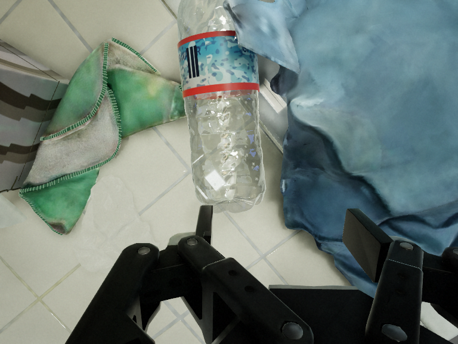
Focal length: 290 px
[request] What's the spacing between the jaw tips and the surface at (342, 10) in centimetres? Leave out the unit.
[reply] 16.0
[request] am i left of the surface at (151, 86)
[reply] no
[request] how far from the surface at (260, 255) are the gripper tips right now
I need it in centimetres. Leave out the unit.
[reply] 13.0
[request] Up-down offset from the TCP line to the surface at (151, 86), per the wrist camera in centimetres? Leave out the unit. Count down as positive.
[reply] -7.3
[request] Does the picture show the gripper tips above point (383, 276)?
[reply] yes
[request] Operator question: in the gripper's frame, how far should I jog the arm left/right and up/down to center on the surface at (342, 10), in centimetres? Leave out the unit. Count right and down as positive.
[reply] [5.7, -12.8]
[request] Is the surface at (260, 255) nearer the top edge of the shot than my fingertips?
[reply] no
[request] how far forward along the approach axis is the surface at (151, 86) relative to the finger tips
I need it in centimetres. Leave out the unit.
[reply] 11.6
